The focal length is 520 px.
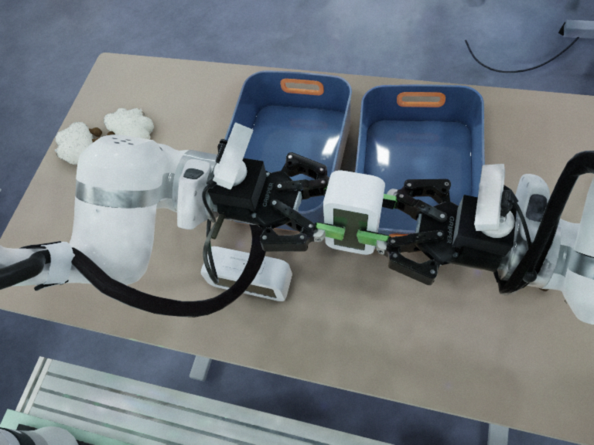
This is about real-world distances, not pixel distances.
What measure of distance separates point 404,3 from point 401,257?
6.636 ft

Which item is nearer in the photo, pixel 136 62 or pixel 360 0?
pixel 136 62

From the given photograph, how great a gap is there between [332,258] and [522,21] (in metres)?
1.827

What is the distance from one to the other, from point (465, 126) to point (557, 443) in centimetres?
105.0

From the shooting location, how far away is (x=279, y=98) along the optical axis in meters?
1.004

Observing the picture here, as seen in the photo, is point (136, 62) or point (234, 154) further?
point (136, 62)

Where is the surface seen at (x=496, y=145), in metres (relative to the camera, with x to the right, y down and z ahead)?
(0.353, -0.136, 0.922)

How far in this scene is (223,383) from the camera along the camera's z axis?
5.523 ft

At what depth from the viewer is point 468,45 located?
215.4 centimetres

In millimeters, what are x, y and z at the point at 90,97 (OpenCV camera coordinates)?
(-445, -268, 1119)

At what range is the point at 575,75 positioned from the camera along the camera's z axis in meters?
2.022

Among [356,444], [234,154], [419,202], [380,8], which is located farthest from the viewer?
[380,8]

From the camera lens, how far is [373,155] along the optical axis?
935 millimetres

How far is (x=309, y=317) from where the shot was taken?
0.827 meters

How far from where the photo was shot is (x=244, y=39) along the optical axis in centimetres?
238.2

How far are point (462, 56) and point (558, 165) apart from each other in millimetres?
1413

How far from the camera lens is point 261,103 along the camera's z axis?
39.89 inches
